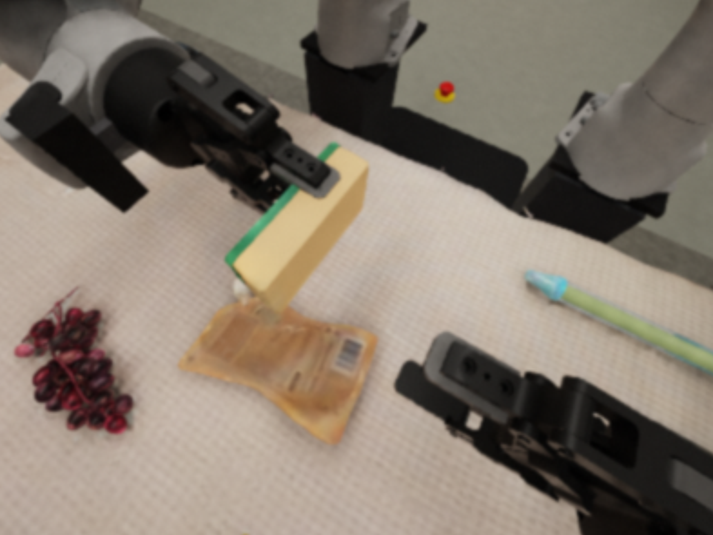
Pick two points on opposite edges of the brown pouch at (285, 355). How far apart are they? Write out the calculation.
True size ~ 18.6 cm
Opposite edges: (212, 318), (359, 393)
Apparent size = sqrt((359 - 212)**2 + (393 - 318)**2) = 165 px
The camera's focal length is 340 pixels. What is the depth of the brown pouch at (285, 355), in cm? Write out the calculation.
Depth = focal length * true size / apparent size = 340 * 18.6 / 165 = 38.3 cm
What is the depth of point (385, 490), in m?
0.336
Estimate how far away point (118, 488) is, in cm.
32.6
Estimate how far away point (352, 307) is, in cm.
42.3
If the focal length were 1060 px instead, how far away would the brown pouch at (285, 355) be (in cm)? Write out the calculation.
Depth = focal length * true size / apparent size = 1060 * 18.6 / 165 = 119.5 cm
